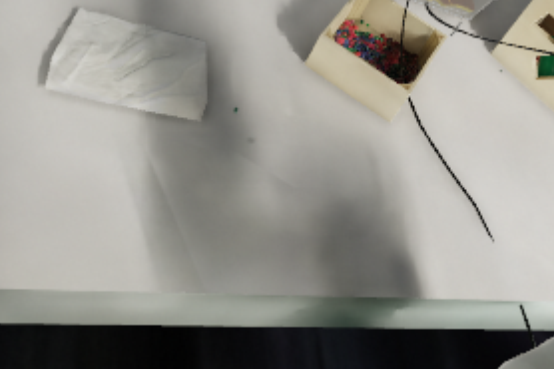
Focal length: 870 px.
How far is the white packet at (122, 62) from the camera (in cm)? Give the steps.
Real span ≈ 18.0 cm
Edges: (58, 47), (206, 82)
Span in the image = sqrt((206 - 58)^2 + (82 - 47)^2) = 152 px
Depth = focal length * real span / span in the image = 870 * 18.0 / 152 = 103.0 cm
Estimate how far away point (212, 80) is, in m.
1.065
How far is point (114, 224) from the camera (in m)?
0.910
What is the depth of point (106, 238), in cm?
89.7
